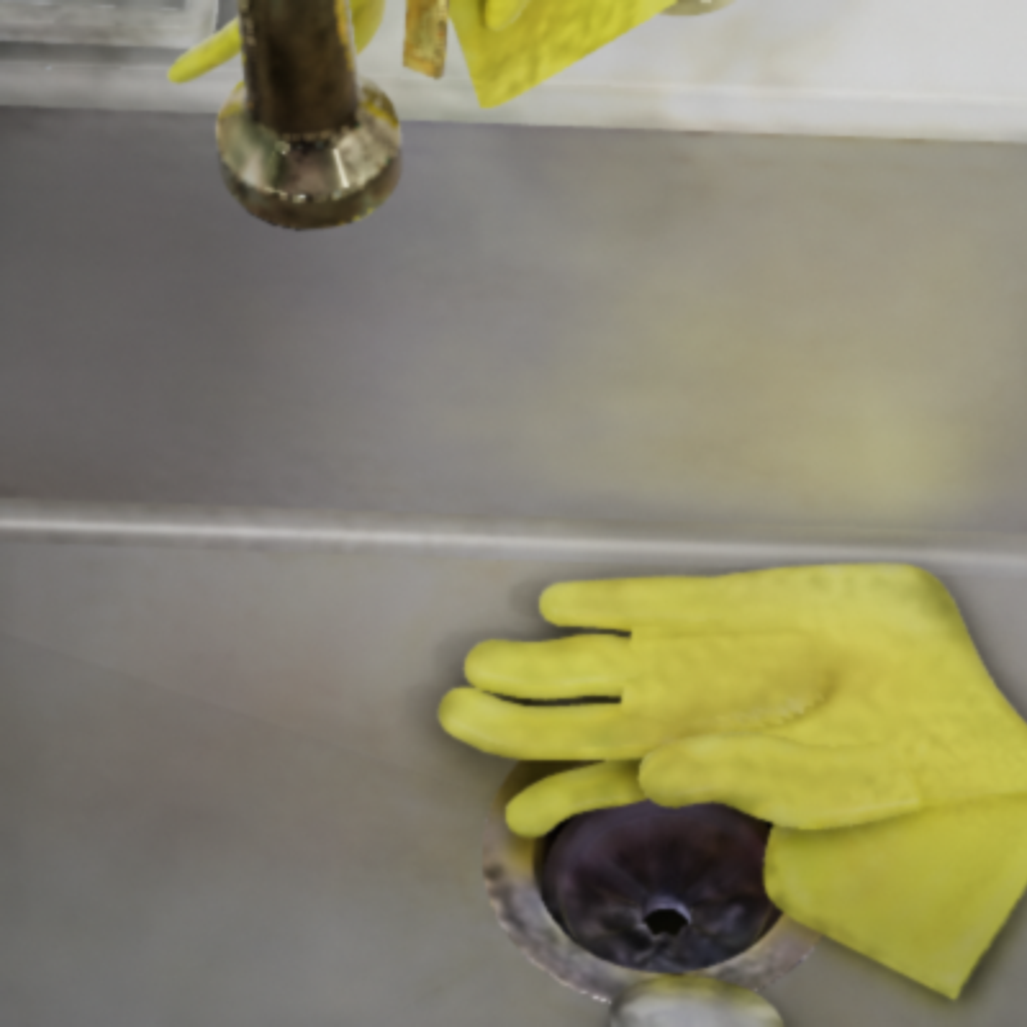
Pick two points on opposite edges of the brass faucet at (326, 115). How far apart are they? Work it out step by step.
Actual size ≈ 4.8 cm
Endpoints: (218, 115), (397, 115)
Size in pixels = 397 - 218 = 179 px
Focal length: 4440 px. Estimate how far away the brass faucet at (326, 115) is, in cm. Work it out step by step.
Depth = focal length · actual size / size in pixels = 4440 · 4.8 / 179 = 119.1 cm
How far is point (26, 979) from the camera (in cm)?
144.1
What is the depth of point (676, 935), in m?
1.516
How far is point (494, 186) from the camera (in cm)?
140.8
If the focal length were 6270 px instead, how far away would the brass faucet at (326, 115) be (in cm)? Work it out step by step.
Depth = focal length · actual size / size in pixels = 6270 · 4.8 / 179 = 168.1 cm
